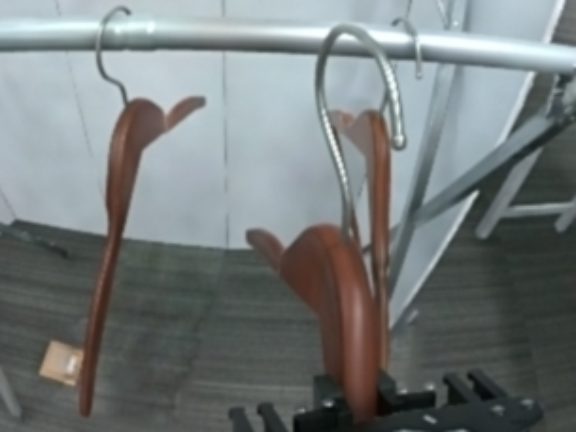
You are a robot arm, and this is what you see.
- Estimate the distance between the camera and the brown wooden hanger at 350,351.
- 0.16 metres
- What is the depth value of the point at 220,202?
- 1.40 metres
- Checking: how far is the point at 172,242 from my camera right now?
- 1.59 metres
- Which is at a greater distance from the camera, the point at 50,125 or the point at 476,272?
- the point at 476,272
